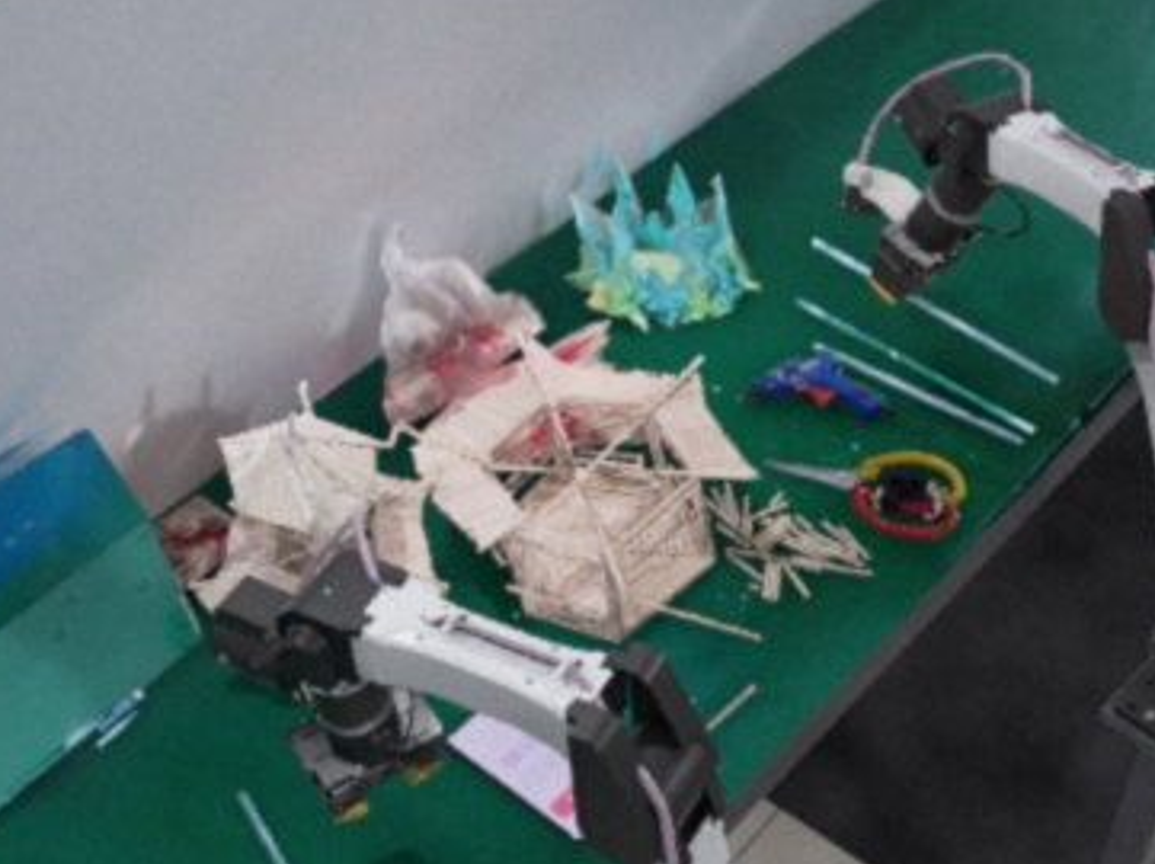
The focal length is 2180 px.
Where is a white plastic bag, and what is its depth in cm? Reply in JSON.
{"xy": [430, 350], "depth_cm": 219.1}
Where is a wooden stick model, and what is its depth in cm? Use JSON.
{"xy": [593, 609], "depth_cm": 204.5}
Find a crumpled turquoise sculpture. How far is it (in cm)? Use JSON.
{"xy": [679, 241], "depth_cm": 232.3}
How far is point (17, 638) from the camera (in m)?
1.868
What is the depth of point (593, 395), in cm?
208.3
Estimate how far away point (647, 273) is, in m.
2.330
